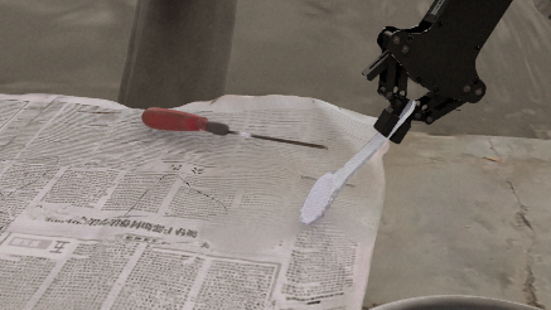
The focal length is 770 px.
1. Depth to the red handled screwdriver located at (151,115), please. Give it in centimetres. Leave out the unit.
80.5
2. Please tell me the depth of the white utensil located at (320,200) as seen from the camera. Give it in centimetres. Leave out the unit.
64.1
3. Camera-to-point at (394,82) range (centimetres)? Leave out the unit.
58.4
4. Which one is deeper in the image, the point at (411,39) or the point at (256,101)?
point at (256,101)
5. How far from the white utensil located at (320,200) is the point at (256,101) (centimetres)? Leave out the unit.
23.9
6. Who's closer to the camera, the point at (365,71) or the point at (93,166)?
point at (365,71)
7. Estimate depth: the point at (341,148). Give it in centimetres. Leave out the unit.
76.1
